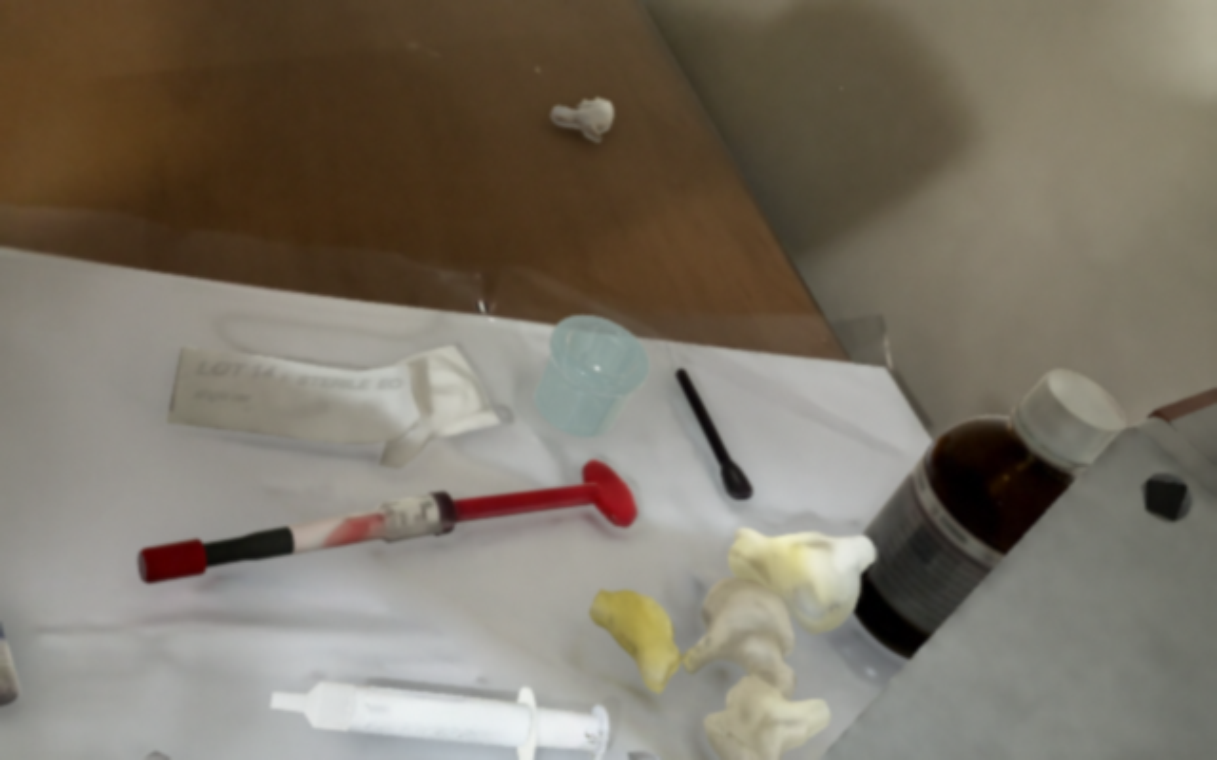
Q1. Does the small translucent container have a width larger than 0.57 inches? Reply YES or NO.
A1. YES

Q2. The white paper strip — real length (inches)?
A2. 2.9

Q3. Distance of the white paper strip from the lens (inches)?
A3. 14.4

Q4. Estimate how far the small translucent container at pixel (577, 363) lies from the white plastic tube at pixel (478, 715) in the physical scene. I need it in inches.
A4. 5.2

